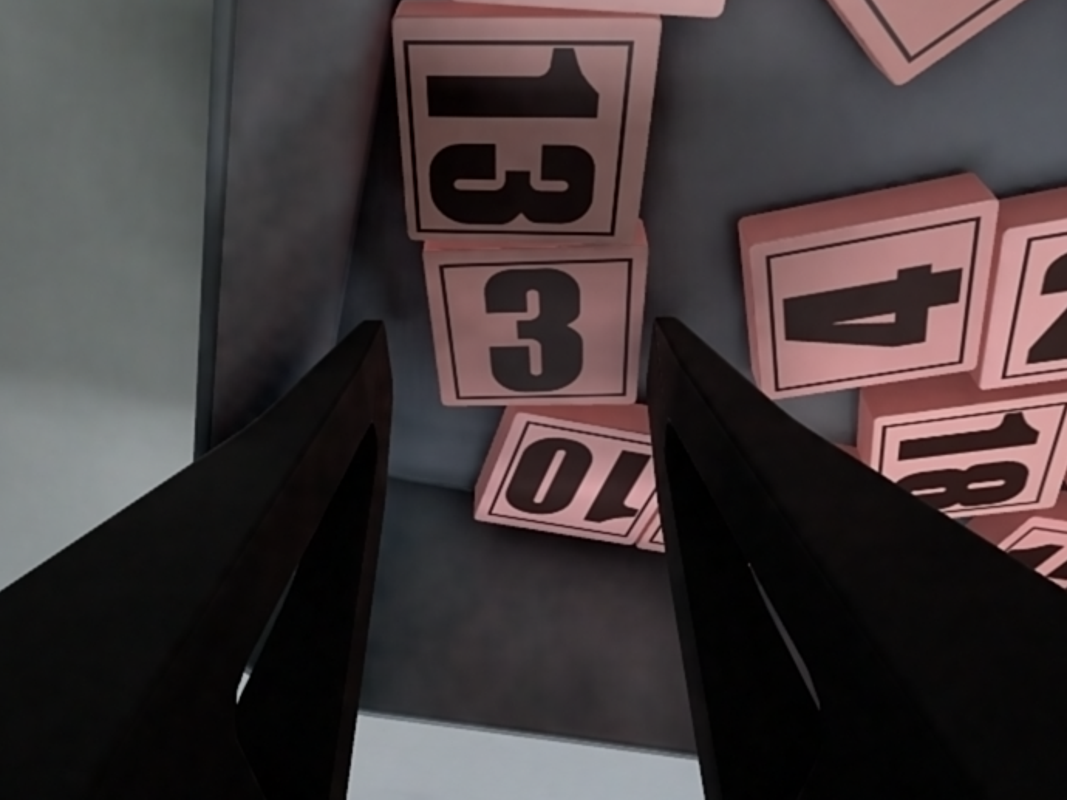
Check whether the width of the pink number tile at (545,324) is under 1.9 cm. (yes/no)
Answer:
no
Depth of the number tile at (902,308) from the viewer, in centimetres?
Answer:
11.0
